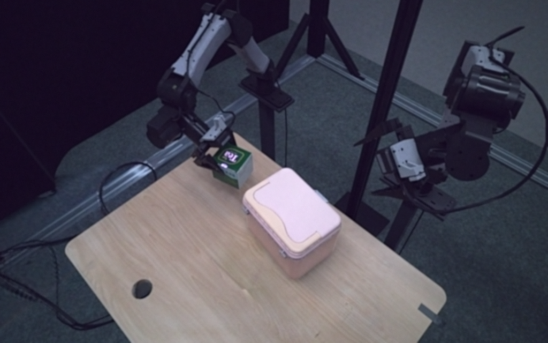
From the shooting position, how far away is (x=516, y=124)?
210.7cm

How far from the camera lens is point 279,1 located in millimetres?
2476

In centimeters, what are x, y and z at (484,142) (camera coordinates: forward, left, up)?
(51.5, -28.3, 3.9)

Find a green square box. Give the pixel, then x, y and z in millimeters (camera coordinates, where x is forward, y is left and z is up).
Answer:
(232, 165), at (957, 104, 14)

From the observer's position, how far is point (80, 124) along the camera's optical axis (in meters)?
1.983

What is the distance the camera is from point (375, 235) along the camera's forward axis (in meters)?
1.682

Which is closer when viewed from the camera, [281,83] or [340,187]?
[340,187]

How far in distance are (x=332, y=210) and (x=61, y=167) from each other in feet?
5.316

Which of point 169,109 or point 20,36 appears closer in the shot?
point 169,109

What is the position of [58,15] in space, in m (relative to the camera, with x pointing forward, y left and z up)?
(1.573, 0.885, 0.639)

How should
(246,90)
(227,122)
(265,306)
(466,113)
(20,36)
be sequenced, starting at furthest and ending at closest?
(227,122) → (20,36) → (246,90) → (265,306) → (466,113)

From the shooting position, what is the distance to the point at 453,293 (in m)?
1.532

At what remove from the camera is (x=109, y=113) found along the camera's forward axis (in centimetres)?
206.9

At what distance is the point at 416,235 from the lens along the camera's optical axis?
169.2 cm

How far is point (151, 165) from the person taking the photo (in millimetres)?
1930

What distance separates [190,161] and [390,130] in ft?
2.311

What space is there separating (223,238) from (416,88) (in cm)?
174.2

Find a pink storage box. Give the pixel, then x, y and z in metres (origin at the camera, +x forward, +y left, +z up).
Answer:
(285, 200), at (0.914, -0.027, -0.070)

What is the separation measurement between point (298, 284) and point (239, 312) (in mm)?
158
